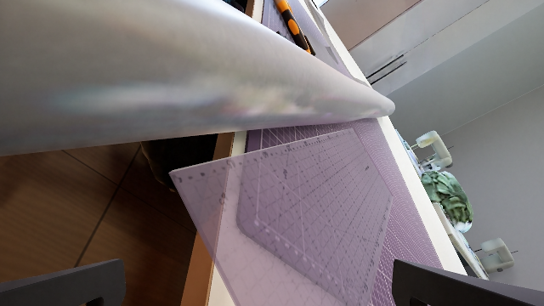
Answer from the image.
- Which one is less deep in the scene, the clear ruler at pixel <274, 216> or the point at <190, 270>?
= point at <190, 270>
- Need to know if the point at <159, 225> is further from the camera than the point at <312, 112>. True or false?
= True
- The point at <242, 18> vs the point at <89, 79>: is the first one nearer the camera? True or false?
= False
- how far away is the point at <273, 131> from the camera in this shot
In centimeters, please. Number only.
= 27.4
- What is the true 3D distance from the point at <273, 131> to the clear ruler at pixel <274, 216>? In centimeters, please. Number only.
= 9.4
- If I'm looking through this camera, how far away is the point at <423, 295>? In centimeters, please. Number only.
= 9.2
- How much distance lies between the point at <159, 225> and the point at <312, 112>, point to point? In centimeters, please. Number only.
= 107.9
